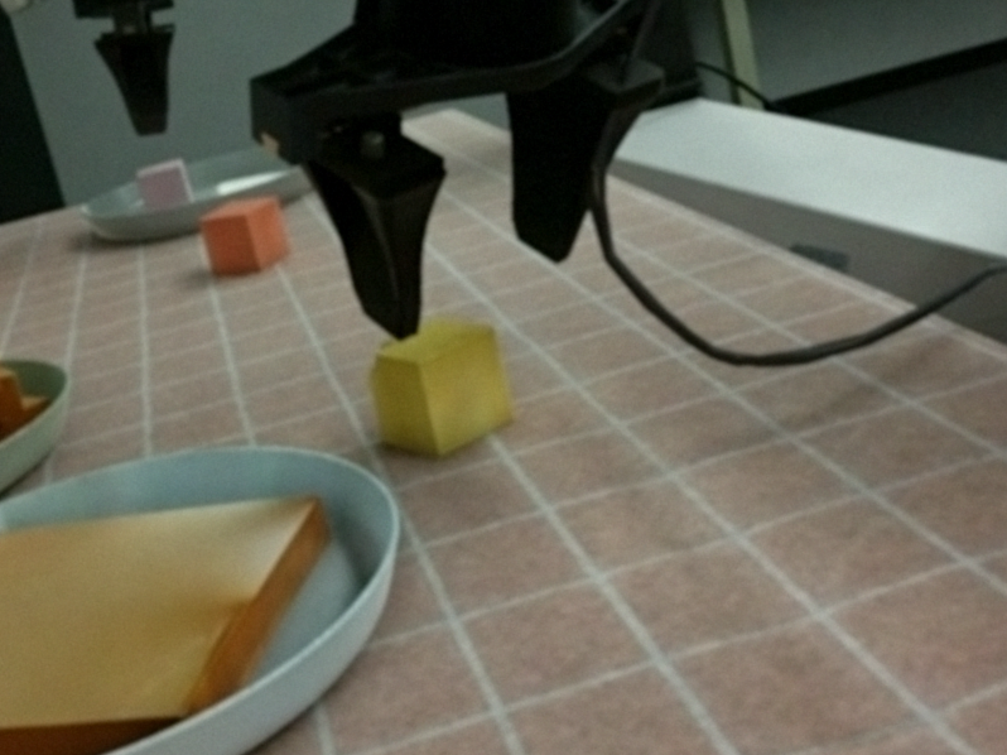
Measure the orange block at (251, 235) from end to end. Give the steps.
Actual size ≈ 4.6 cm
Edges: (205, 247), (283, 227)
Size in the image = √((283 - 205)² + (247 - 227)²) = 81 px
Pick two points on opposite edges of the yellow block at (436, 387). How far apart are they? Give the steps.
Actual size ≈ 4.7 cm
Edges: (373, 402), (504, 372)
Size in the image = √((504 - 373)² + (402 - 372)²) = 134 px
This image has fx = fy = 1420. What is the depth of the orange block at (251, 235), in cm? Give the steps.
Distance = focal length · actual size / size in the image = 1420 · 4.6 / 81 = 80.6 cm
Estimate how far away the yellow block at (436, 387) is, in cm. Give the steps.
Distance = focal length · actual size / size in the image = 1420 · 4.7 / 134 = 49.8 cm
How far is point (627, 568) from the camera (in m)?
0.37
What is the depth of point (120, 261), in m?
0.92
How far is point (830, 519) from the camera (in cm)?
36.9
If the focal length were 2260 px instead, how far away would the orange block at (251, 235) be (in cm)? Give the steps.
Distance = focal length · actual size / size in the image = 2260 · 4.6 / 81 = 128.3 cm
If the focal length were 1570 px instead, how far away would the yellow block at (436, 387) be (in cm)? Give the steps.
Distance = focal length · actual size / size in the image = 1570 · 4.7 / 134 = 55.1 cm
